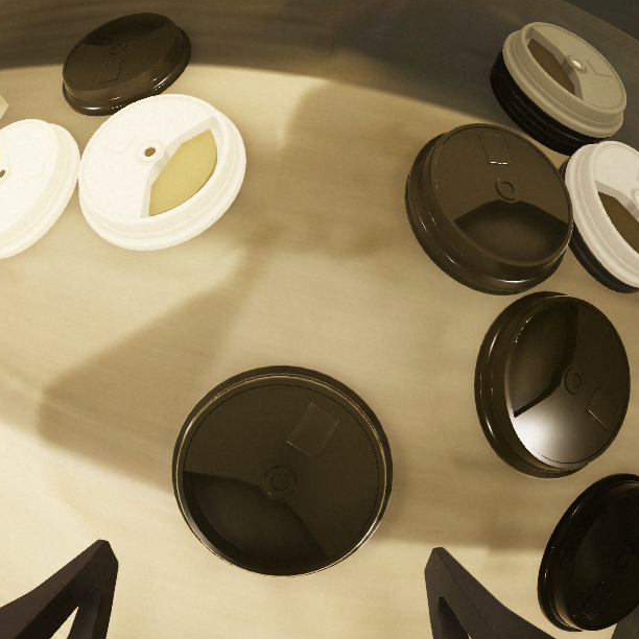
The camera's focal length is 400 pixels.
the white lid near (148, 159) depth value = 6.7 in
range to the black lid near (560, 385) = 6.3 in
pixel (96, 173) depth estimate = 6.7 in
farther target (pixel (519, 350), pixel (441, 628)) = Pixel (519, 350)
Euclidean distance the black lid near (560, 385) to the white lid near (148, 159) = 8.7 in
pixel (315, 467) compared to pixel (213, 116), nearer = Pixel (315, 467)
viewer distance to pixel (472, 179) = 6.8 in
